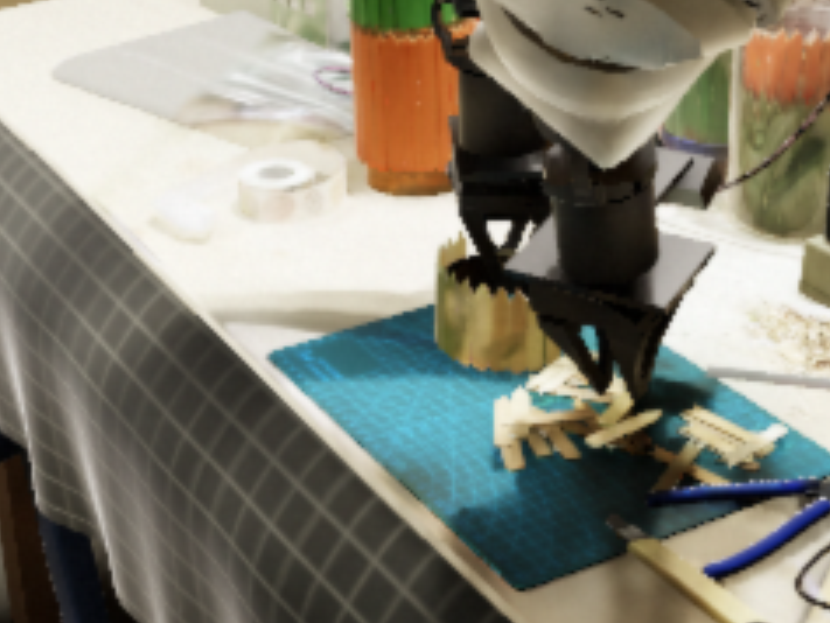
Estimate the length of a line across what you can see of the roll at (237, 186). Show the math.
Real size ≈ 14.7 cm
Edges: (161, 192), (346, 178)
Apparent size = √((346 - 161)² + (192 - 178)²) = 186 px
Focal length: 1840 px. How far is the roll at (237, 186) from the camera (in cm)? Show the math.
Distance = focal length · real size / apparent size = 1840 · 14.7 / 186 = 145.4 cm
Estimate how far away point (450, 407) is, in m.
1.133
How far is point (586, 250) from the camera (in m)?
1.012
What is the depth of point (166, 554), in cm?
126.7
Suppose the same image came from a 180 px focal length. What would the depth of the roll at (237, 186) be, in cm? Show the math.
Distance = focal length · real size / apparent size = 180 · 14.7 / 186 = 14.2 cm
